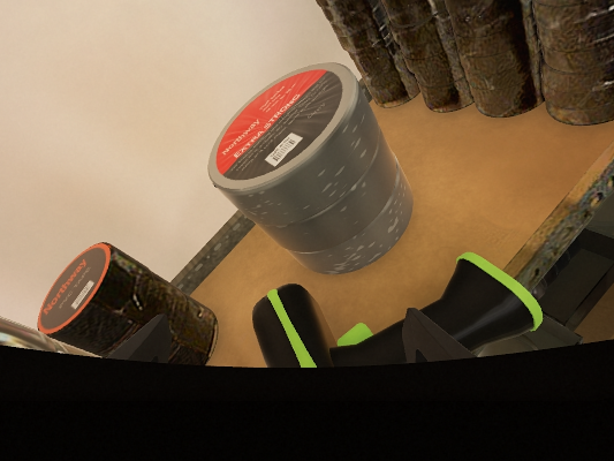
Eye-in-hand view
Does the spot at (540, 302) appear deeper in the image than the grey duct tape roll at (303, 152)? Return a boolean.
true
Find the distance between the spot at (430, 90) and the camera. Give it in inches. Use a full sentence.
The spot at (430, 90) sits 16.3 inches from the camera.
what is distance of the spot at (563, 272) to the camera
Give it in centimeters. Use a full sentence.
Along the camera's viewing axis, the spot at (563, 272) is 75.1 centimeters out.
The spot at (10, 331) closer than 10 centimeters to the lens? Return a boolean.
false
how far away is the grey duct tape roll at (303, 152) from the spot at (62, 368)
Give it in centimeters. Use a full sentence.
The distance of the spot at (62, 368) from the grey duct tape roll at (303, 152) is about 25.8 centimeters.
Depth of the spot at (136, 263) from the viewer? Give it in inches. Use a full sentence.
From where the picture was taken, the spot at (136, 263) is about 13.9 inches away.
